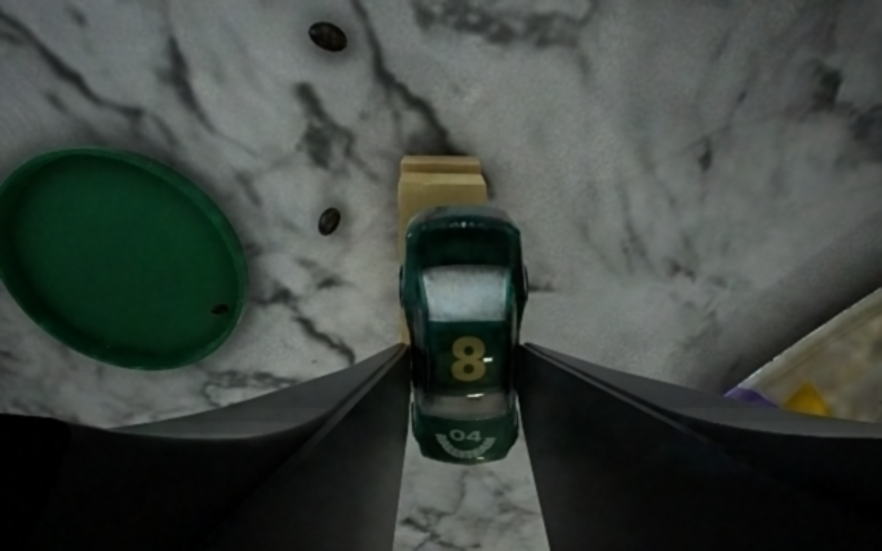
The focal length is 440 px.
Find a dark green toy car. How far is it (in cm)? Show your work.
Location: (477, 284)
Edges: (409, 335), (519, 335)
Size in the image = 519 - 409 = 110 px
True size ≈ 2.4 cm
Depth = focal length * true size / size in the image = 440 * 2.4 / 110 = 9.6 cm
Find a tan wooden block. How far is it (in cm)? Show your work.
Location: (407, 164)
Edges: (401, 164), (480, 165)
Size in the image = sqrt((480 - 401)^2 + (165 - 164)^2) = 79 px
True size ≈ 2.5 cm
Depth = focal length * true size / size in the image = 440 * 2.5 / 79 = 13.9 cm
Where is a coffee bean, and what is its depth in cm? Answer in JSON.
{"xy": [325, 35], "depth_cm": 13.1}
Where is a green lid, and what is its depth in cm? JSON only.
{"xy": [144, 274], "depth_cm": 16.5}
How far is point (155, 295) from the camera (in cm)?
16.9
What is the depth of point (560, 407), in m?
0.070
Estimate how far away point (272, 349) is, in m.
0.184
